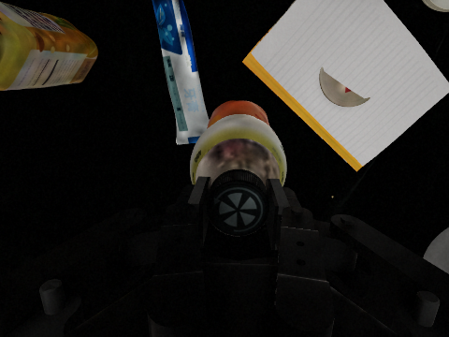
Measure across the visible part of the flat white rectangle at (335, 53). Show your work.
True size ≈ 20.6 cm
Edges: (288, 8), (410, 125)
Size in the image = sqrt((410 - 288)^2 + (125 - 8)^2) = 169 px
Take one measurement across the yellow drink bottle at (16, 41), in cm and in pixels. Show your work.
True size ≈ 7.1 cm
Edges: (16, 6), (16, 89)
Size in the image = 89 - 6 = 83 px
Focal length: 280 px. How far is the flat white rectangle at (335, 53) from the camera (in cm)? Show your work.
Distance from the camera = focal length * true size / size in the image = 280 * 20.6 / 169 = 34.1 cm
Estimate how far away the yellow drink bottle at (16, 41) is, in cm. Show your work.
Distance from the camera = focal length * true size / size in the image = 280 * 7.1 / 83 = 24.0 cm
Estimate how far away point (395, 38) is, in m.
0.319
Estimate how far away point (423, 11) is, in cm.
32.5
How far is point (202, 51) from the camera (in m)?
0.339
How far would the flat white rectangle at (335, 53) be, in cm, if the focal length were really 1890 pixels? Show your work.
Distance from the camera = focal length * true size / size in the image = 1890 * 20.6 / 169 = 230.4 cm
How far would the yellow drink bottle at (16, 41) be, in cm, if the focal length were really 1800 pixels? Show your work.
Distance from the camera = focal length * true size / size in the image = 1800 * 7.1 / 83 = 154.0 cm
